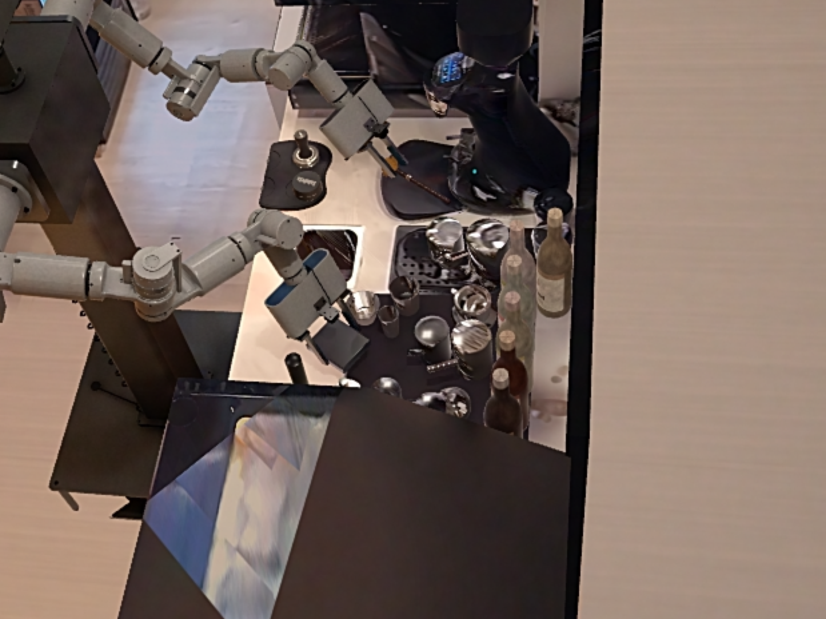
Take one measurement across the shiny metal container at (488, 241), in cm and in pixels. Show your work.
True size ≈ 12.2 cm
Endpoints: (471, 270), (501, 221)
Size in the image = sqrt((501 - 471)^2 + (270 - 221)^2) = 57 px
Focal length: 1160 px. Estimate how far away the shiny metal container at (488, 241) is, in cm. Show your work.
Depth = focal length * true size / size in the image = 1160 * 12.2 / 57 = 248.3 cm
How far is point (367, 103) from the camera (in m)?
2.478
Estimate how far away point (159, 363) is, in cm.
279.8
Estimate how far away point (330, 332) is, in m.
2.335
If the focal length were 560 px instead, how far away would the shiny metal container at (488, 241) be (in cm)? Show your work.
Depth = focal length * true size / size in the image = 560 * 12.2 / 57 = 119.9 cm
